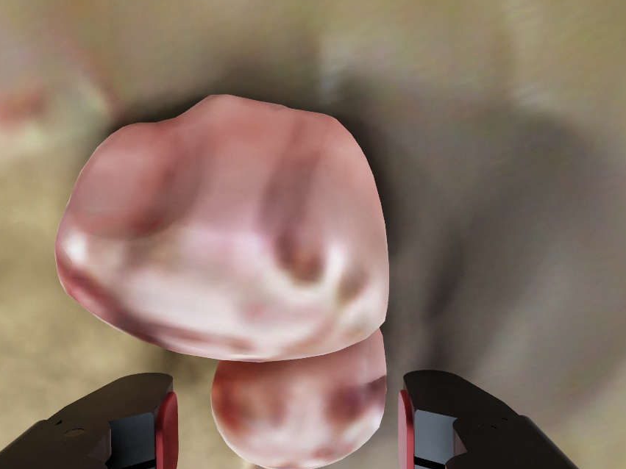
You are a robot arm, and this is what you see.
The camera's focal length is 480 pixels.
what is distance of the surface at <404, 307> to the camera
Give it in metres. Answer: 0.224 m
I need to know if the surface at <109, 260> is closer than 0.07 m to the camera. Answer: no
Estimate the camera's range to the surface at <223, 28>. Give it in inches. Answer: 8.0 in
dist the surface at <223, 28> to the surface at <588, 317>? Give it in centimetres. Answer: 20.8 cm
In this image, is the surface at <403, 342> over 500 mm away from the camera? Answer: no
